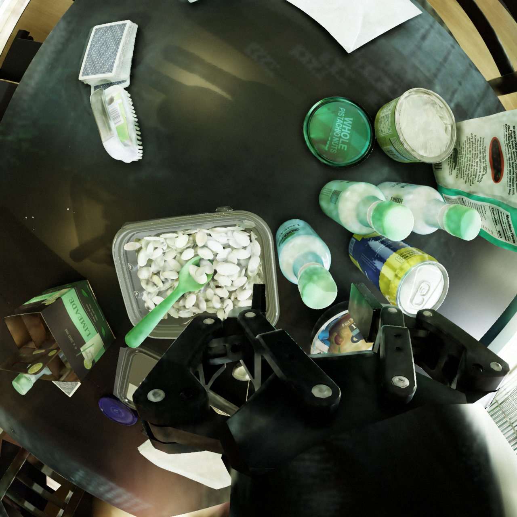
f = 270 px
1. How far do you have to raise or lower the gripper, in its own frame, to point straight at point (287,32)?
The up/down move of the end effector in its own frame that lines it up with point (287,32) is 0.265 m up.
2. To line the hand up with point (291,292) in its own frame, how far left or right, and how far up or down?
To center point (291,292) on the tool axis, the gripper moves 0.011 m right and 0.078 m down.
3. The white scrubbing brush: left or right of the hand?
The answer is left.
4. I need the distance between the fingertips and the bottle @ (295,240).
It's 0.072 m.
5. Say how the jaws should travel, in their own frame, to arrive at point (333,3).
Roughly 0.065 m right, 0.319 m up and 0.165 m forward.
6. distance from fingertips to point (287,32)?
It's 0.316 m.
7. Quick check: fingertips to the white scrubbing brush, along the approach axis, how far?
0.111 m.
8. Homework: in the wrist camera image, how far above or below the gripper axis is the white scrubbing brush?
Jog 0.131 m up.
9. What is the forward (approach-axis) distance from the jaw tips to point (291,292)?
Roughly 0.169 m ahead of the tips.
